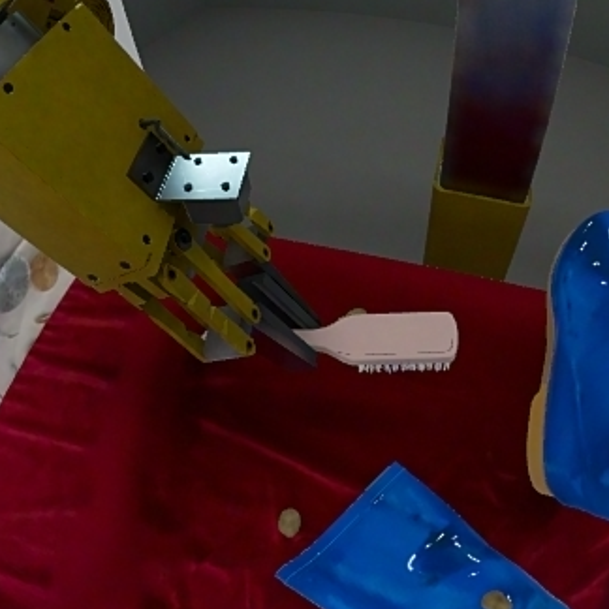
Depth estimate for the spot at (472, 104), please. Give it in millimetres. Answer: roughly 539mm
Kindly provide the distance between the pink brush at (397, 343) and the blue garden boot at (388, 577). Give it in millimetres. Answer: roughly 244mm
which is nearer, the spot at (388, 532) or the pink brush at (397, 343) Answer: the pink brush at (397, 343)
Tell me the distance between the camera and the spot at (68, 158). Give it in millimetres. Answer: roughly 142mm
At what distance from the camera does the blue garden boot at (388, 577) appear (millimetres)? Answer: roughly 367mm
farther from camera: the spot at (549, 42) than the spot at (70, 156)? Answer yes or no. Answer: yes
